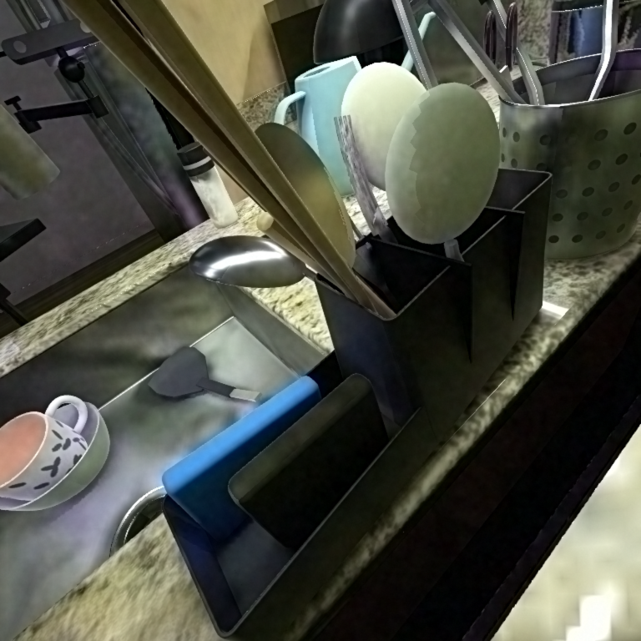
[request] Can you tell me which is farther away, the steel spoon seen at (x=249, y=266) or the white spoon seen at (x=451, y=144)?
A. the steel spoon
B. the white spoon
[reply] A.
[request] Compute the depth of the point at (x=138, y=542) in camera coordinates.
A. 48.9 cm
B. 24.6 cm
C. 12.3 cm
D. 6.2 cm
[reply] B.
[request] Check whether the distance from the camera to the dark grey spatula seen at (x=174, y=381) is below 29 cm.
A. Yes
B. No
[reply] B.
[request] What's the depth to the fork seen at (x=359, y=188)?
A. 55.7 cm
B. 34.6 cm
C. 21.5 cm
D. 89.7 cm
[reply] C.
